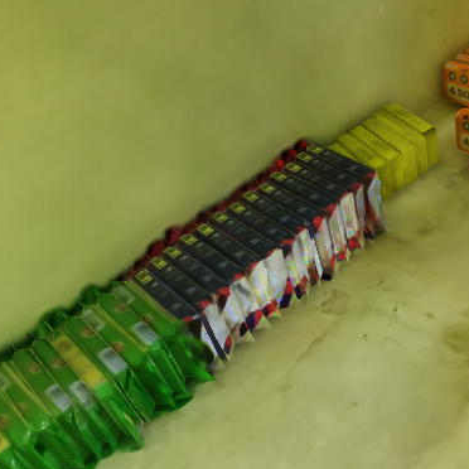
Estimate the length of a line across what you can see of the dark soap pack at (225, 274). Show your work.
Physical size ~ 9.9 cm
Endpoints: (189, 233), (270, 327)
Apparent size = sqrt((270 - 189)**2 + (327 - 233)**2) = 124 px
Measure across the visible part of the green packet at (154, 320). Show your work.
Physical size ~ 10.0 cm
Endpoints: (121, 282), (204, 379)
Apparent size = sqrt((204 - 121)**2 + (379 - 282)**2) = 128 px
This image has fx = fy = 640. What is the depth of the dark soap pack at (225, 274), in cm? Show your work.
Distance = focal length * physical size / apparent size = 640 * 9.9 / 124 = 51.1 cm
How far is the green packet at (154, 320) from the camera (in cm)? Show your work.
Distance = focal length * physical size / apparent size = 640 * 10.0 / 128 = 50.0 cm
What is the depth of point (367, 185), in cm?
51.8
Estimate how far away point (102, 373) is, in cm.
43.3
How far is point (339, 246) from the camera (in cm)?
52.5
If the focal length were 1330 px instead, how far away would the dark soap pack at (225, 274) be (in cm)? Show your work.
Distance = focal length * physical size / apparent size = 1330 * 9.9 / 124 = 106.2 cm
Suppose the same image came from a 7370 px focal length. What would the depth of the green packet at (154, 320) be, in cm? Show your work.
Distance = focal length * physical size / apparent size = 7370 * 10.0 / 128 = 575.8 cm
